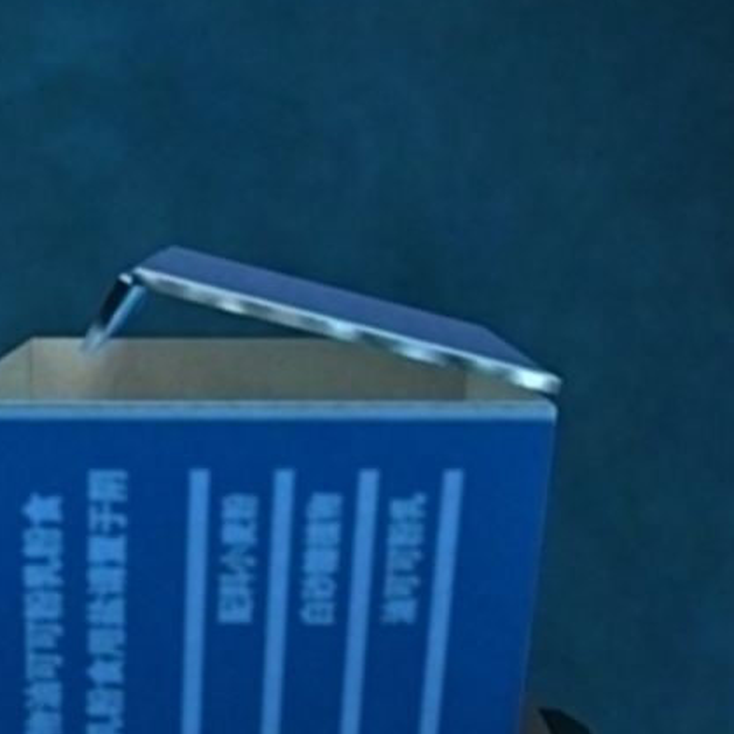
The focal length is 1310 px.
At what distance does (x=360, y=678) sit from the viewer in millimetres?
111

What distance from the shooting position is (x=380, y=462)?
108 mm

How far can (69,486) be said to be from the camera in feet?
0.35

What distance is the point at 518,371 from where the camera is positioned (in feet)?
0.36

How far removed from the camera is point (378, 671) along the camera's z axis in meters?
0.11
